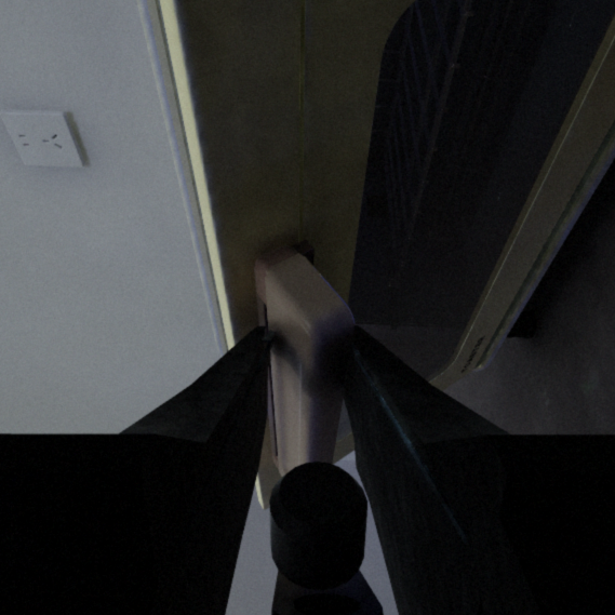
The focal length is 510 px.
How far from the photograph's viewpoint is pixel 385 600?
1333 millimetres

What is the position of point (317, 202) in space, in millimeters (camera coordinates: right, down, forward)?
(2, -25, 117)

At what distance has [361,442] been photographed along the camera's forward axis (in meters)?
0.117

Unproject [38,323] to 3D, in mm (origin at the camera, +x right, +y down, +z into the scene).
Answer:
(-545, 27, 1019)

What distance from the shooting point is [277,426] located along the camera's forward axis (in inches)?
7.18

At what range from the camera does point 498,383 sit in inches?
15.72

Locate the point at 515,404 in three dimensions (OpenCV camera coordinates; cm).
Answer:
(14.4, 6.5, 36.8)

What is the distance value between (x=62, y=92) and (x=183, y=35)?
645 mm

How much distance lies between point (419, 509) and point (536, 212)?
154mm

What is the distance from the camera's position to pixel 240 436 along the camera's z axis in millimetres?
103

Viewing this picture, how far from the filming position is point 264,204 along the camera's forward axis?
107 mm

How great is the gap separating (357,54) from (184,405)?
0.235 ft

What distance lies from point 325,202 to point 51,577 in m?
0.087

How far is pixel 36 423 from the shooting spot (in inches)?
55.86

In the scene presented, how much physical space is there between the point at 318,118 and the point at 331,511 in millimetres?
74

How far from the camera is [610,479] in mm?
57

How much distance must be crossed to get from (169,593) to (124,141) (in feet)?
2.240

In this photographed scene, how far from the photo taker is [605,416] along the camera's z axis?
258mm
